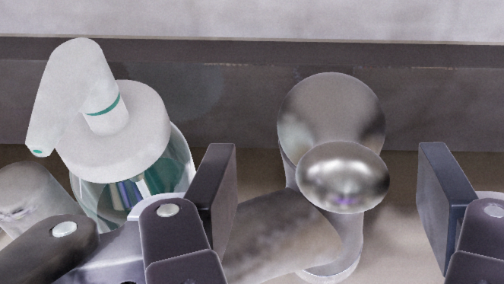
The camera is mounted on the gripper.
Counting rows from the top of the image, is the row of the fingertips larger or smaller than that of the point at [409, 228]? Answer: The row number is smaller for the fingertips.
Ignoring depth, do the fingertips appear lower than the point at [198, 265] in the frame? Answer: No.
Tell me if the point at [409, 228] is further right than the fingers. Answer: yes
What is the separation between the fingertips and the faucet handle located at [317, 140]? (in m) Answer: Something like 0.014 m.
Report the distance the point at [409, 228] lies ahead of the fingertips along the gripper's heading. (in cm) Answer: About 16.9 cm.
